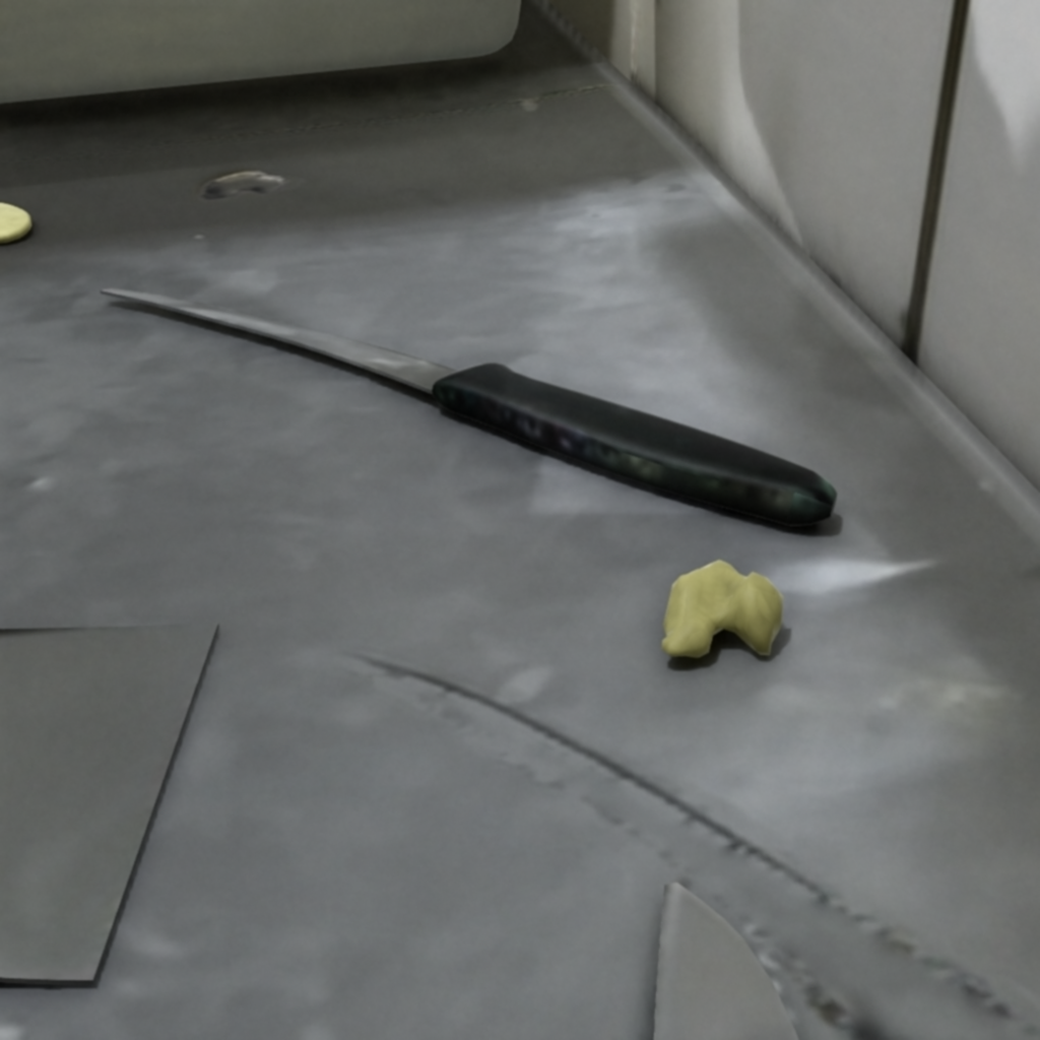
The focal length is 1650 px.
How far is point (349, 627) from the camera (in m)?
0.330
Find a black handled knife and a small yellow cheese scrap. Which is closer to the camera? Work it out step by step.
Black handled knife: at (572, 424), depth: about 38.0 cm
Small yellow cheese scrap: at (733, 608), depth: about 31.9 cm
Compare the depths: 31.9 < 38.0
Closer: small yellow cheese scrap
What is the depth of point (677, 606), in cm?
32.1
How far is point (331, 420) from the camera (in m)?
0.403
